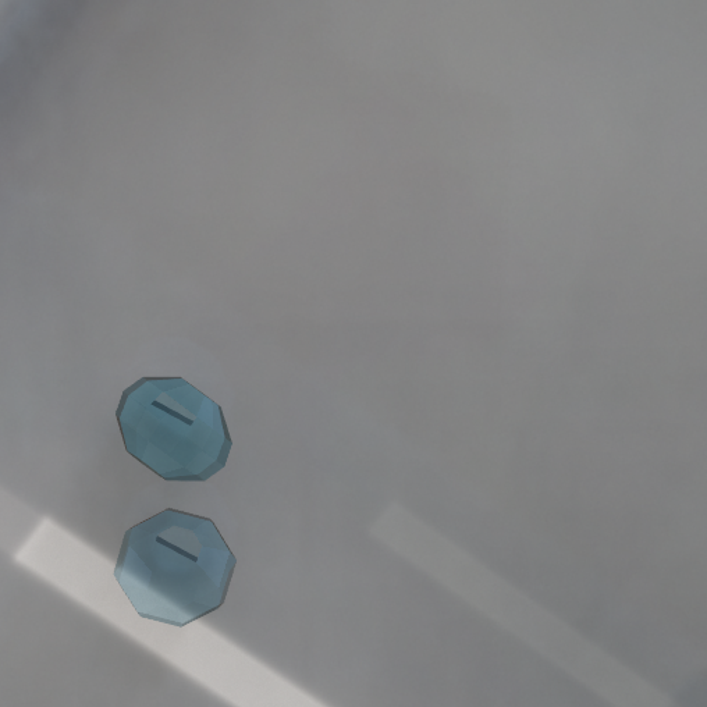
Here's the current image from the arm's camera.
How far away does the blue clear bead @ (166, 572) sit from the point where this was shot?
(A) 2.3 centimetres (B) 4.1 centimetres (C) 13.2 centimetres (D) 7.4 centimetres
(C)
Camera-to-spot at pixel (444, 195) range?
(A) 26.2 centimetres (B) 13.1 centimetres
(B)
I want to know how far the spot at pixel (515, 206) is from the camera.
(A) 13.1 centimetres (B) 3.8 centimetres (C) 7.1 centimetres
(A)
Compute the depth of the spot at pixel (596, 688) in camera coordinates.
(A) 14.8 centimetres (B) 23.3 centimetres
(A)
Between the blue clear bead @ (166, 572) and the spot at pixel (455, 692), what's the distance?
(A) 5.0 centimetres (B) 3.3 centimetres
(B)
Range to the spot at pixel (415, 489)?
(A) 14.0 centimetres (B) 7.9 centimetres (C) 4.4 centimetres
(A)
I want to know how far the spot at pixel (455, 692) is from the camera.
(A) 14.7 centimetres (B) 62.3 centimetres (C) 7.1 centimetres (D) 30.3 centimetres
(A)
